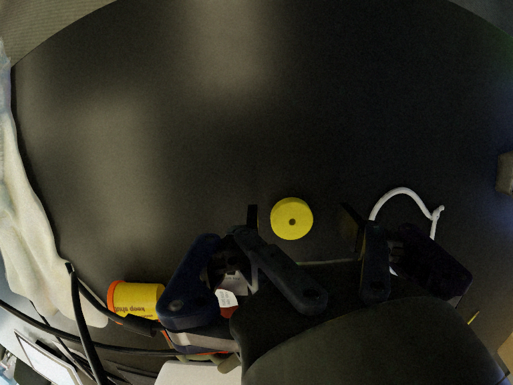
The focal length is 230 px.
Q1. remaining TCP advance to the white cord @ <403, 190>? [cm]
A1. 0.8

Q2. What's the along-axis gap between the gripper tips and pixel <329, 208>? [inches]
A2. 0.5

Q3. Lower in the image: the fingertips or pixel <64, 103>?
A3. The fingertips

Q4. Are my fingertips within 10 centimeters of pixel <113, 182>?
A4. Nope

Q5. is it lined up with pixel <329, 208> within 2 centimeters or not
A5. Nope

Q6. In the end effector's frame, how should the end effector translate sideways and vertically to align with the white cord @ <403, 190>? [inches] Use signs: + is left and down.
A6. -3.9, -0.6

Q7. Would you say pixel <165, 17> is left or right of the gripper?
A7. left

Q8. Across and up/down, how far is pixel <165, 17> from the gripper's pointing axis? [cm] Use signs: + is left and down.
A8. 10.3, -15.6

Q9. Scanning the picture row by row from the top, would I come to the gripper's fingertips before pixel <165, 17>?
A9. Nope

